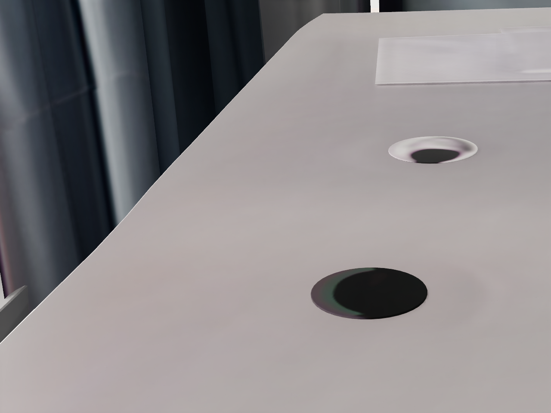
1. Does the black cable grommet @ 351,284 or the white cable grommet @ 406,152 sit farther from the camera?
The white cable grommet.
2. Does the surface at 421,40 or the surface at 283,285 sit farther from the camera?
The surface at 421,40.
3. Does the surface at 533,305 or the loose sheet @ 521,30 sit farther from the camera?
The loose sheet @ 521,30.
4. Does the surface at 273,372 or the loose translucent sheets @ 519,47 sit farther from the camera?
The loose translucent sheets @ 519,47.
5. Does the surface at 212,128 or the surface at 111,385 sit farther from the camera?
The surface at 212,128.
6. How far would I have to move to get from the surface at 111,385 to the loose translucent sheets @ 519,47 in a straight line?
592mm.
7. How far off is the surface at 401,364 from whoever took this picture?
343mm.
